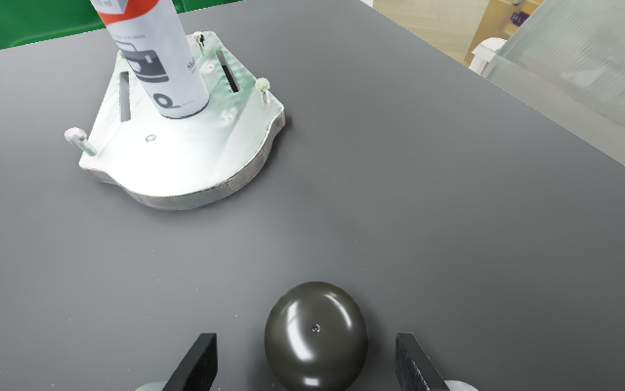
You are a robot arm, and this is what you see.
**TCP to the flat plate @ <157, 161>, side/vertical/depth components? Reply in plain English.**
The flat plate is 12.9 centimeters left, 9.6 centimeters up and 9.1 centimeters forward.

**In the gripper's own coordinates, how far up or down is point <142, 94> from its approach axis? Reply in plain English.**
17.1 centimeters up in the tool frame.

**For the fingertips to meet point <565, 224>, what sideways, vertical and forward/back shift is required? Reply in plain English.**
Roughly 19.6 centimeters right, 4.8 centimeters up and 6.5 centimeters forward.

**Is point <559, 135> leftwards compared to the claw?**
no

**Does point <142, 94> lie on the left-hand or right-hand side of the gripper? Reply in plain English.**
Going by the photo, left.

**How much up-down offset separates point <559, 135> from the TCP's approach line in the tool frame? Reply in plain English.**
12.3 centimeters up relative to the gripper axis.

